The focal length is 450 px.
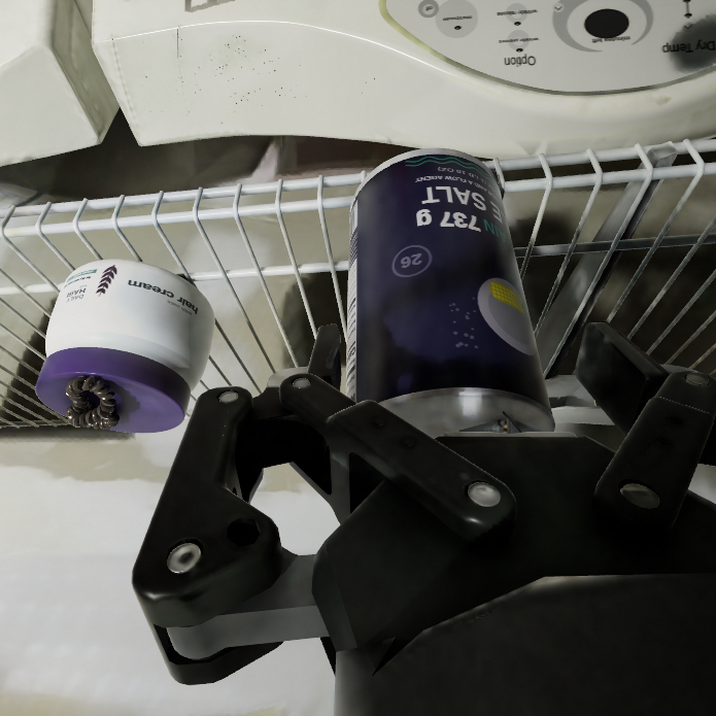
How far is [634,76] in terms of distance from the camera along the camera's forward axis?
36.8 cm

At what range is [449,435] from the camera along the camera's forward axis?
0.104 meters

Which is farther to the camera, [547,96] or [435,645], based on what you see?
[547,96]

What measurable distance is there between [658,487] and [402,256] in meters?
0.136

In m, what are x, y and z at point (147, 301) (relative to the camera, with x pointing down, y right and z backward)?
(-0.035, -0.130, -0.275)

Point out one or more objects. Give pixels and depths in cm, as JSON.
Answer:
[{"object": "white container", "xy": [150, 303], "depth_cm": 27.6}, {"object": "coiled hair ties", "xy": [81, 407], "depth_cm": 26.6}]

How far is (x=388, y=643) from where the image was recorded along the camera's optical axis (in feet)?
0.199

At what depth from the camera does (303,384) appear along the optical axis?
116mm

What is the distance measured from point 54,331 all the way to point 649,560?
305 millimetres

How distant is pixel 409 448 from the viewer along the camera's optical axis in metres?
0.088

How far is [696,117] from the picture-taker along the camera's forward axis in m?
0.389

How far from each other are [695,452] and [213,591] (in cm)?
8.9

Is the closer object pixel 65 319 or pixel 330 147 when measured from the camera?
pixel 65 319

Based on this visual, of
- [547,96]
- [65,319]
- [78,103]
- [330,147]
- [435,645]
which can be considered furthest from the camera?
[330,147]

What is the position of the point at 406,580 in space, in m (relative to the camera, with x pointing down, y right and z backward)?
(0.035, 0.007, -0.070)

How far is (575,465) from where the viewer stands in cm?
9.3

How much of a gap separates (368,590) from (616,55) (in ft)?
1.501

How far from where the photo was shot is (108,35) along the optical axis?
0.391 meters
